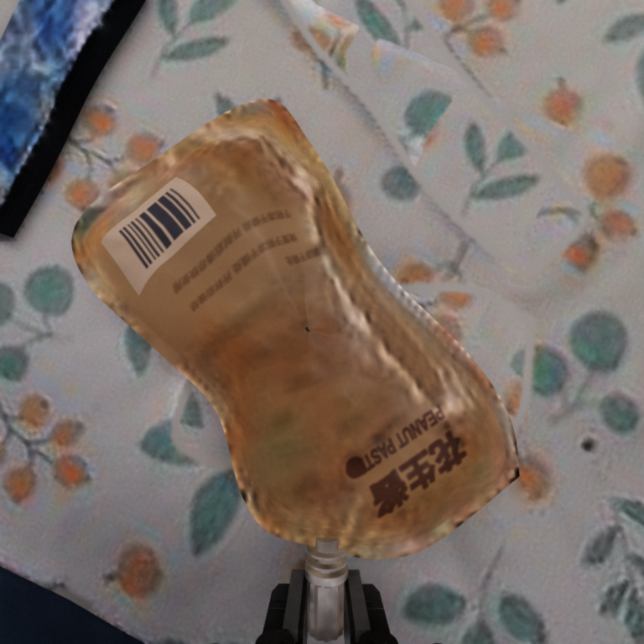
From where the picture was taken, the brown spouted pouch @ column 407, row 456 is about 14.6 cm away.
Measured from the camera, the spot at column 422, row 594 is 22.2 cm away.
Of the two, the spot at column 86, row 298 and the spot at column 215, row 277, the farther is the spot at column 86, row 298.
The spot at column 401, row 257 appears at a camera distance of 23.4 cm.
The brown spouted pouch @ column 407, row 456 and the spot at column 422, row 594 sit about 13.0 cm from each other.
